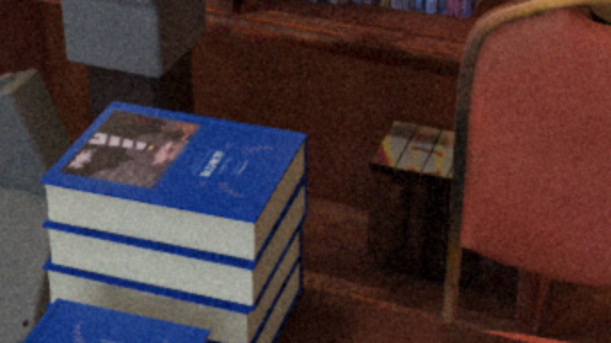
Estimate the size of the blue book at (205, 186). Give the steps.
True span ~ 22.6 cm
Edge pixels: (56, 162), (290, 201)
Span in the image = sqrt((290 - 56)**2 + (201 - 162)**2) = 237 px
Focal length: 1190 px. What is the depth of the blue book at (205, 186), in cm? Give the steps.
Depth = focal length * true span / span in the image = 1190 * 22.6 / 237 = 113.5 cm
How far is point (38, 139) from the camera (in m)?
1.90
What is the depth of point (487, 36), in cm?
169.6
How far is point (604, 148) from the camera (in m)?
1.67
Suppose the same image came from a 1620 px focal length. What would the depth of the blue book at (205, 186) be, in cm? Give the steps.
Depth = focal length * true span / span in the image = 1620 * 22.6 / 237 = 154.5 cm
